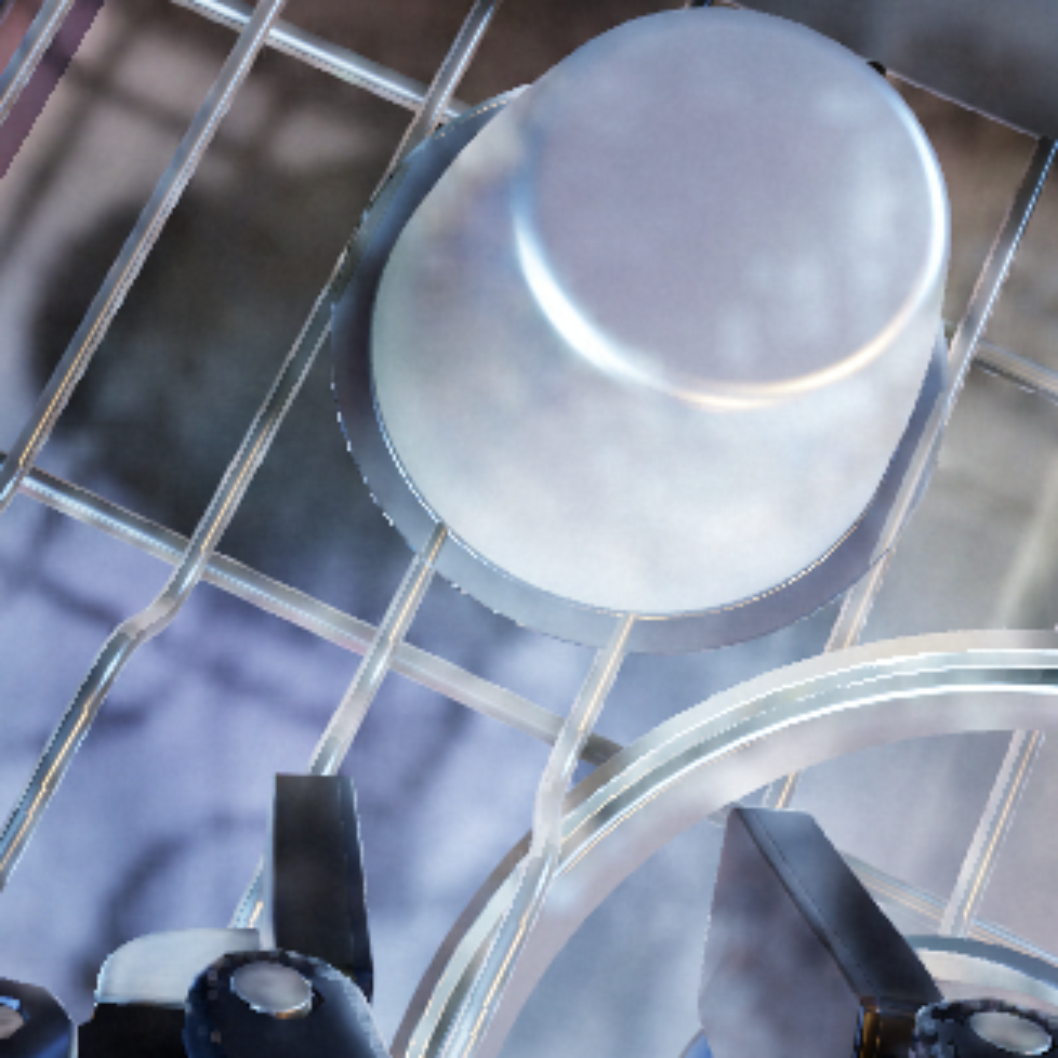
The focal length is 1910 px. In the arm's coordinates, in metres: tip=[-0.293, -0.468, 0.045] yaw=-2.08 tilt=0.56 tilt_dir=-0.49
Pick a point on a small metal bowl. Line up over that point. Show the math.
Small metal bowl: pixel (741, 212)
Going straight down, the gripper lands at: (369, 989)
Gap right in the image ≈ 0.035 m
Gap up in the image ≈ 0.094 m
Image right, in the arm's axes = (cos(yaw), sin(yaw)) = (cos(-2.08), sin(-2.08)) = (-0.487, -0.873)
Image up, in the arm's axes = (-sin(yaw), cos(yaw)) = (0.873, -0.487)
Move = gap right × image right + gap up × image up = 0.035 × (-0.487, -0.873) + 0.094 × (0.873, -0.487) = (0.065, -0.076) m
Target = tip + move = (-0.293, -0.468) + (0.065, -0.076) = (-0.228, -0.544) m
Length of the move = √(0.065² + (-0.076)²) = 0.100 m
Already lined up (within 0.02 m)? 0.100 ≥ 0.02, so no
